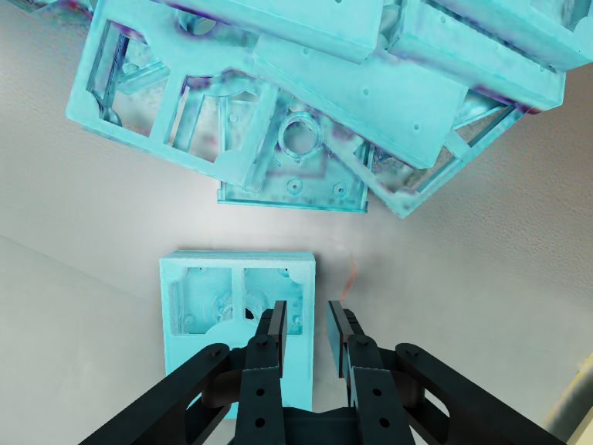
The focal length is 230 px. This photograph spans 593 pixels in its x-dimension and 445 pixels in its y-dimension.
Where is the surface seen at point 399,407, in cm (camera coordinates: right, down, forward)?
(2.8, 5.0, 6.2)

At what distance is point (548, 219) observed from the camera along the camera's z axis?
0.533 ft

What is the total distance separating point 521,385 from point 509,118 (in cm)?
20.1

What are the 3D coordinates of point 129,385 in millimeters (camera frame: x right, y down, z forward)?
(-129, 125, 175)

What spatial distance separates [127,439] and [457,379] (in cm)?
10.0

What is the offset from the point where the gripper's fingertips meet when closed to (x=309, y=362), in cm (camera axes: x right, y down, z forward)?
(0.2, 3.5, 1.6)

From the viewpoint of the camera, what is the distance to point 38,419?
17.8cm

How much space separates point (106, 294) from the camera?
166 millimetres

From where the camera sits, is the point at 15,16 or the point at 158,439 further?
the point at 15,16

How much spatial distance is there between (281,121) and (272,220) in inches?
2.54

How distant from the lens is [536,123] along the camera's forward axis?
154mm

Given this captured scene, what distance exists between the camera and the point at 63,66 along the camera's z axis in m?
0.15

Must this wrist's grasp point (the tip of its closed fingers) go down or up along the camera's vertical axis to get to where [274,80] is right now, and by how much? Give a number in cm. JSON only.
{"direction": "up", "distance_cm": 12.1}

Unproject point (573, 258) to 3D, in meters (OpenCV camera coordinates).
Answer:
(0.203, 0.026, 0.166)

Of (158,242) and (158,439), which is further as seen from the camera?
(158,242)

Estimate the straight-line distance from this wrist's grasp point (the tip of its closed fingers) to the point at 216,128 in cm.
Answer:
13.7

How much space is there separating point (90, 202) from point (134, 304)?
78 mm

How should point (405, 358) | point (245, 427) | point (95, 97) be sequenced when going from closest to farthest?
point (245, 427) → point (405, 358) → point (95, 97)

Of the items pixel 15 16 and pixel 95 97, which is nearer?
pixel 95 97

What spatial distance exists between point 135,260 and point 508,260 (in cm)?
27.1

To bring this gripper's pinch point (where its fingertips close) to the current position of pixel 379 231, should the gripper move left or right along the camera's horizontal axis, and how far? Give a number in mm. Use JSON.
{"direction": "right", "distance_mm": 53}

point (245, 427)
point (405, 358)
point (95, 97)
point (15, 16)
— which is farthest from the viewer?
point (15, 16)

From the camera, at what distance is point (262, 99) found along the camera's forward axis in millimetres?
110

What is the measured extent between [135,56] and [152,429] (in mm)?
196

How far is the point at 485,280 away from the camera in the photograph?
0.549 feet

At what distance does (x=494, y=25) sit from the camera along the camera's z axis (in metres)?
0.10

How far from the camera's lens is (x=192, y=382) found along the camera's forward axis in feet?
0.25
